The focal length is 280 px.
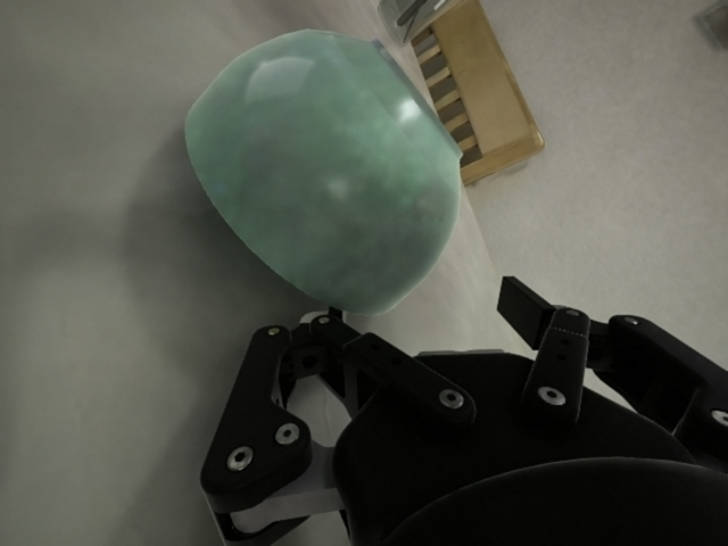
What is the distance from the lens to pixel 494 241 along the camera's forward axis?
643mm

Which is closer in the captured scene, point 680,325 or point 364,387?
point 364,387

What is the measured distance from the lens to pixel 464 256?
0.393 meters

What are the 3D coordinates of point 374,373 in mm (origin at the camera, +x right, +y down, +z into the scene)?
(3, 29, 82)

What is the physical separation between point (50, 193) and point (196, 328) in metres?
0.064

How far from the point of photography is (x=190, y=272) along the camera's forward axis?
0.117 metres

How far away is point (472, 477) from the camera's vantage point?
0.059 metres

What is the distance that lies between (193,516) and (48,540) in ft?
0.114

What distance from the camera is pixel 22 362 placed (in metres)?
0.077

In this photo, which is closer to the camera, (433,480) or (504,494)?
(504,494)

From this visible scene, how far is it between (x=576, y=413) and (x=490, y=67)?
0.724 metres

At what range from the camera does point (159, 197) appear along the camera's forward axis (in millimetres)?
118

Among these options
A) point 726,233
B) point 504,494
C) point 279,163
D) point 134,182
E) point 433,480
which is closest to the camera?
point 504,494

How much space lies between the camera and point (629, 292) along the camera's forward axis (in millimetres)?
491

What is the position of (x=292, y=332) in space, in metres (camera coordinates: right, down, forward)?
(-0.029, 0.024, 0.114)

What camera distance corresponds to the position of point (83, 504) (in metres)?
0.077

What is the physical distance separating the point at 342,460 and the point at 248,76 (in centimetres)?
12.2
